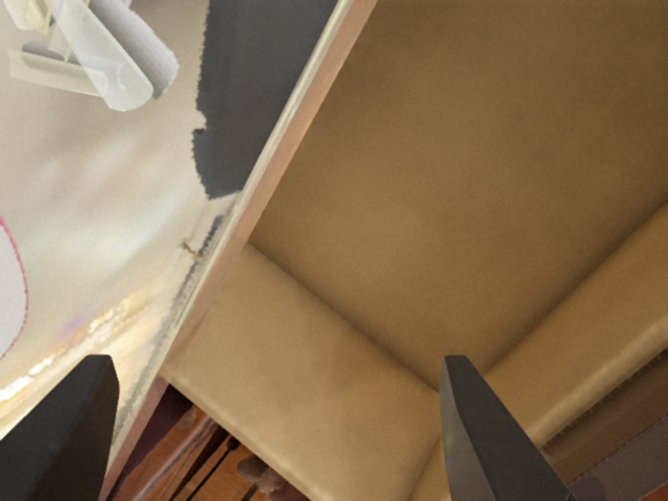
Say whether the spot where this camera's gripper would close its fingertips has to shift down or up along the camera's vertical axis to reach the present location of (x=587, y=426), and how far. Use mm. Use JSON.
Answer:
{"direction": "down", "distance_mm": 42}

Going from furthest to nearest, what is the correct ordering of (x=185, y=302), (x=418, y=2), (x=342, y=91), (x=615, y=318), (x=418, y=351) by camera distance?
(x=418, y=351) > (x=342, y=91) > (x=418, y=2) > (x=615, y=318) > (x=185, y=302)

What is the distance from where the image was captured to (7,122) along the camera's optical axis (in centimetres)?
23.4

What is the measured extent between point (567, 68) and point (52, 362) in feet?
0.87

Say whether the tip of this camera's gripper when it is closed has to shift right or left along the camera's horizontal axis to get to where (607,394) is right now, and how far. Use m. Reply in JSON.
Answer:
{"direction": "right", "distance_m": 0.113}

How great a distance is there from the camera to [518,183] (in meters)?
0.36

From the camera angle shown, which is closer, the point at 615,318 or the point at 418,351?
the point at 615,318

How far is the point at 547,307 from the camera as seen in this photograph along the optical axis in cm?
38.7

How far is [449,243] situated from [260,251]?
0.435ft

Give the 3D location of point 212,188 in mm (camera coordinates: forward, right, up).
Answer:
(207, -36, 19)

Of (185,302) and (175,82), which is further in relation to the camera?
(185,302)

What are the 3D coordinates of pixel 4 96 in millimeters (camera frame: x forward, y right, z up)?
(229, -109, 51)

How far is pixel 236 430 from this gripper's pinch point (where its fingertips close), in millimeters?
249

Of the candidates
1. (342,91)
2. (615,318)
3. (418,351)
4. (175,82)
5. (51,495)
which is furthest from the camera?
(418,351)

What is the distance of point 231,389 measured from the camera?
1.239 feet

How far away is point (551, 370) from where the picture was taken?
1.012 feet

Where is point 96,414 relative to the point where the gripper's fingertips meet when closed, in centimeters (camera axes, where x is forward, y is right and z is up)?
(-1.2, -3.0, -0.5)

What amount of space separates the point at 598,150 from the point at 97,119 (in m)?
0.24

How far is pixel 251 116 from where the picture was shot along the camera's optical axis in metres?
0.19

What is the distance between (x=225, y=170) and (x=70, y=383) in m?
0.10

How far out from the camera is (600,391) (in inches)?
10.15

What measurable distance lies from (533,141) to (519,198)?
1.28 inches

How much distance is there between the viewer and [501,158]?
361 millimetres

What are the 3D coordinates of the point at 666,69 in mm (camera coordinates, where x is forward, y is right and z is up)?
(309, 148, 81)

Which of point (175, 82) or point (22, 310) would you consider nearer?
point (175, 82)

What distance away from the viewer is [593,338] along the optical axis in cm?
28.7
